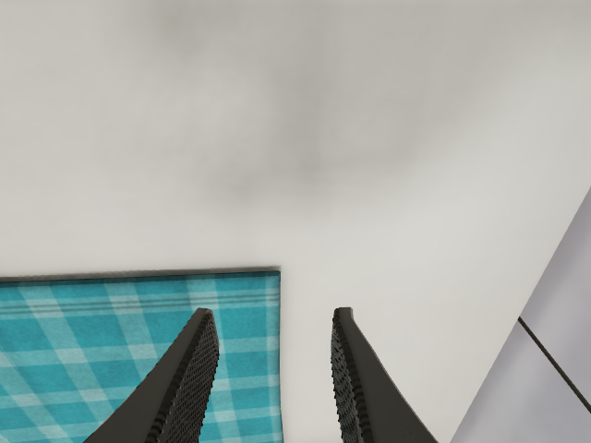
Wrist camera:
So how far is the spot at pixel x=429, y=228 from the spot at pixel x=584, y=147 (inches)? 3.0 inches
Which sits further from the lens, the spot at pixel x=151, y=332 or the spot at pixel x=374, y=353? the spot at pixel x=151, y=332
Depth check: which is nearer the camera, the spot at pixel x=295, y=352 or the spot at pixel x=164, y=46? the spot at pixel x=164, y=46
